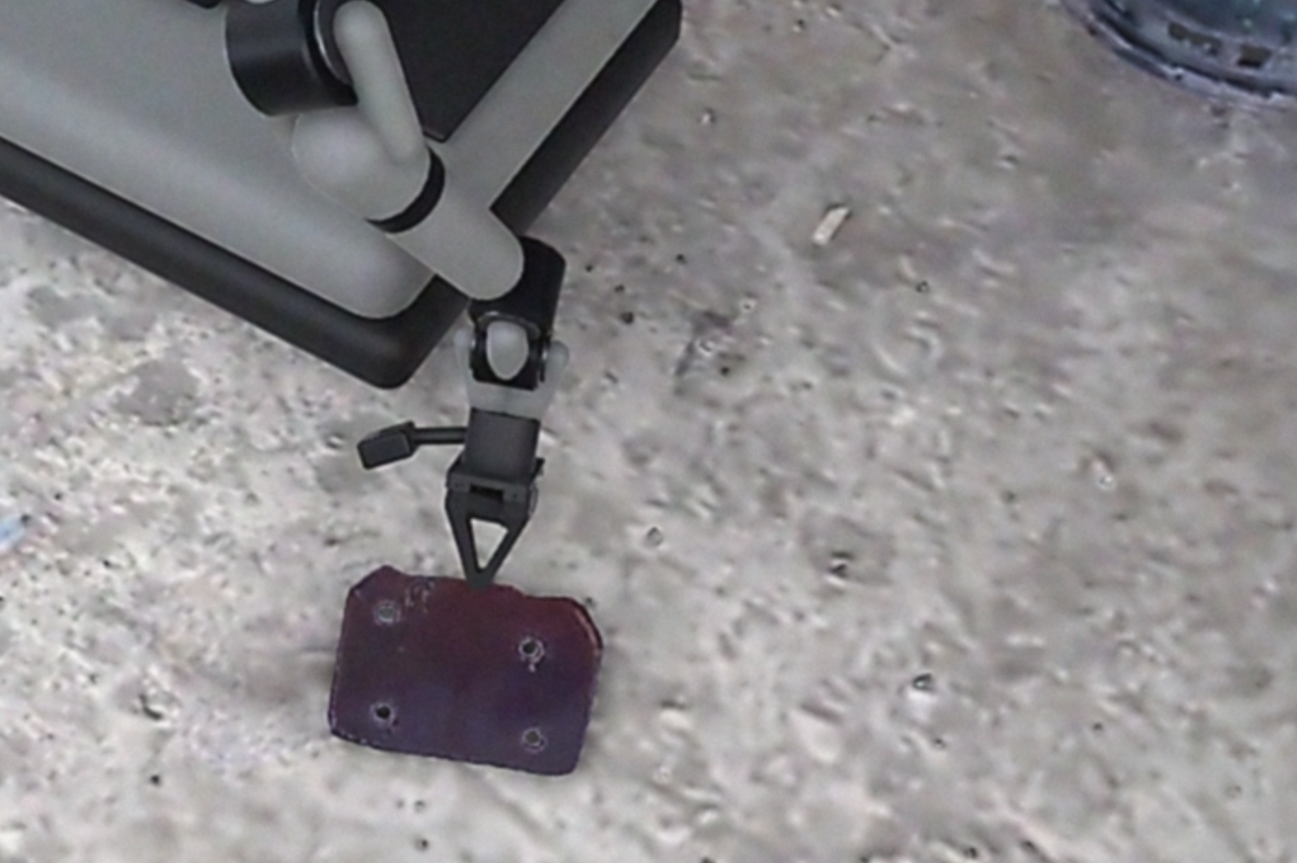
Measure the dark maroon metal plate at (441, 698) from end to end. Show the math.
True size ≈ 20.6 cm
Edge pixels: (337, 650), (595, 691)
Apparent size = √((595 − 337)² + (691 − 650)²) = 261 px
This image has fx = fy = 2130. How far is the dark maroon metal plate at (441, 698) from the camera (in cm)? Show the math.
Distance from the camera = focal length × true size ÷ apparent size = 2130 × 20.6 ÷ 261 = 168.1 cm
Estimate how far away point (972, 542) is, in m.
1.74
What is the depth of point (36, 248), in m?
1.91
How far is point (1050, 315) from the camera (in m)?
1.84
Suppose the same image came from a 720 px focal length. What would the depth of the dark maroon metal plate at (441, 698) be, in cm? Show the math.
Distance from the camera = focal length × true size ÷ apparent size = 720 × 20.6 ÷ 261 = 56.8 cm
